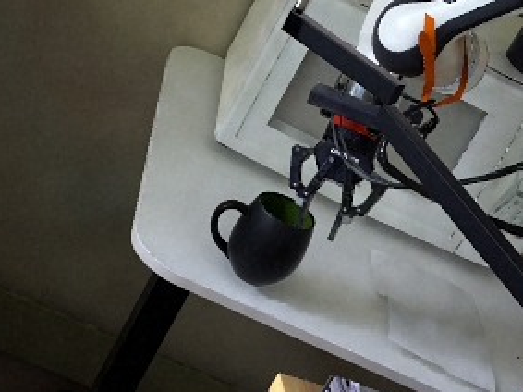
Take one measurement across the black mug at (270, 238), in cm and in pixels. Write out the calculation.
True size ≈ 11.0 cm
Edges: (248, 205), (293, 273)
Size in the image = √((293 − 248)² + (273 − 205)²) = 82 px
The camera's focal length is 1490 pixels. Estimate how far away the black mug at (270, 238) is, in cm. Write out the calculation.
Distance from the camera = focal length × true size ÷ size in the image = 1490 × 11.0 ÷ 82 = 199.9 cm
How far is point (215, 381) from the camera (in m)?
2.963
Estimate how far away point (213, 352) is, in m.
2.953
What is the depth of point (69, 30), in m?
2.668
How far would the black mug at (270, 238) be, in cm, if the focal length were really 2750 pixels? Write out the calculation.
Distance from the camera = focal length × true size ÷ size in the image = 2750 × 11.0 ÷ 82 = 368.9 cm
